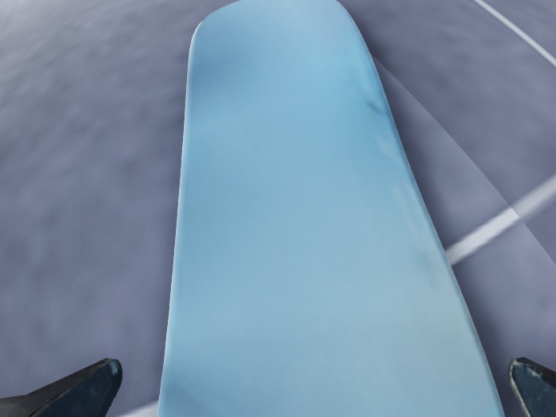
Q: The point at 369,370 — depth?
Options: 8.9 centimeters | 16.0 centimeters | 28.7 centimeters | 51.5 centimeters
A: 8.9 centimeters
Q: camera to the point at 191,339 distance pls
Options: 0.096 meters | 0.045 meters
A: 0.096 meters
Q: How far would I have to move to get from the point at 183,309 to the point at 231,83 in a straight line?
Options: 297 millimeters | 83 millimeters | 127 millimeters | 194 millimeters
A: 83 millimeters
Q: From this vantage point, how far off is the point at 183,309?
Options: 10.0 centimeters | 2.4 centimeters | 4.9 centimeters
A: 10.0 centimeters
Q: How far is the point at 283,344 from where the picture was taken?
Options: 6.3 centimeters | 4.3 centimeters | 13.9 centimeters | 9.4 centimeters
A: 9.4 centimeters
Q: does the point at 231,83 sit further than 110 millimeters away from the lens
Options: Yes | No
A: Yes
